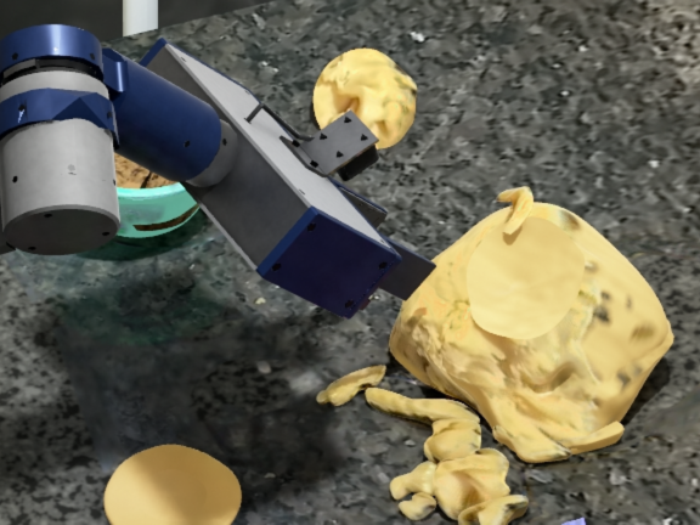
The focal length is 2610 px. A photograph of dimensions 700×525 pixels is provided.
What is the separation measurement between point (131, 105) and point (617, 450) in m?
0.395

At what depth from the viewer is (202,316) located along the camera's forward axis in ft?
5.062

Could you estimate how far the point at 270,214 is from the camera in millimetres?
1298

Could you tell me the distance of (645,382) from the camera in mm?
1524

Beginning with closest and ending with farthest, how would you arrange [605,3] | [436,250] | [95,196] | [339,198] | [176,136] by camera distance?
1. [95,196]
2. [176,136]
3. [339,198]
4. [436,250]
5. [605,3]

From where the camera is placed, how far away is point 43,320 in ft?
5.031

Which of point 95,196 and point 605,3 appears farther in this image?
point 605,3

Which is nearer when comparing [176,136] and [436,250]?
[176,136]

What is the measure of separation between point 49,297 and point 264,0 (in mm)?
1386

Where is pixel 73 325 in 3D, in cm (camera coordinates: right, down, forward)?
(-16.3, 3.7, 153.2)

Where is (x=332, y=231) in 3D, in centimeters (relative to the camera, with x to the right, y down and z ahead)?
(-0.9, -1.5, 129.9)

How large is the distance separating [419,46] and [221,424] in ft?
1.208

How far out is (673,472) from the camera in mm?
1474

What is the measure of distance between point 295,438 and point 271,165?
8.88 inches

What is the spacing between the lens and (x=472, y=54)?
173.5 centimetres

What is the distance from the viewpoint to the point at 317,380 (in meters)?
1.510

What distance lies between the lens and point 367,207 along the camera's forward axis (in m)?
1.471
